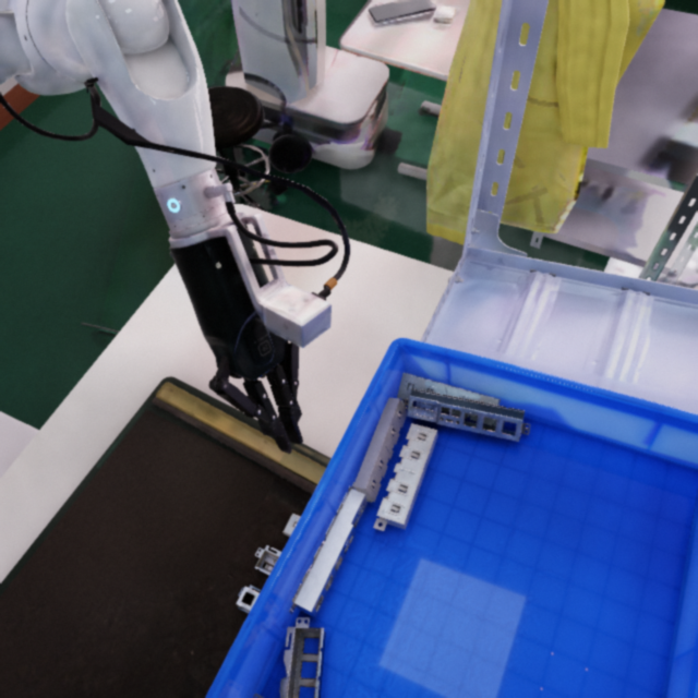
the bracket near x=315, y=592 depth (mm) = 577
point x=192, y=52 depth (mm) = 518
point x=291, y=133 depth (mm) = 2316
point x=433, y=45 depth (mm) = 1750
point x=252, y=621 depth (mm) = 527
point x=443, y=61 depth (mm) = 1703
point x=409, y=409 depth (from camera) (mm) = 684
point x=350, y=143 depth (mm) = 2230
